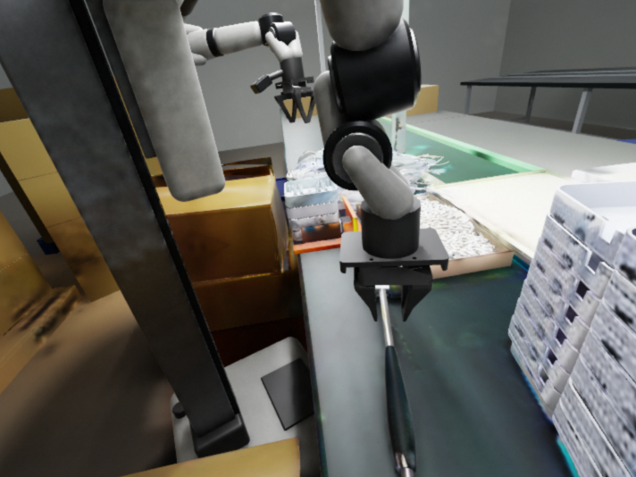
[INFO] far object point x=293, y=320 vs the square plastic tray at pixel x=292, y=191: Point x=293, y=320.
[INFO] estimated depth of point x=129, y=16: 386 mm.
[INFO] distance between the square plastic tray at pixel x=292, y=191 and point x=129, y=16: 394 mm.
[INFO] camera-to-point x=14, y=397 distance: 1260 mm.
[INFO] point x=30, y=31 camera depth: 371 mm.
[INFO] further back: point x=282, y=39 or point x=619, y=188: Point x=282, y=39.
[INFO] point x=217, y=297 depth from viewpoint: 1091 mm.
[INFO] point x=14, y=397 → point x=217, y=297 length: 1070 mm.
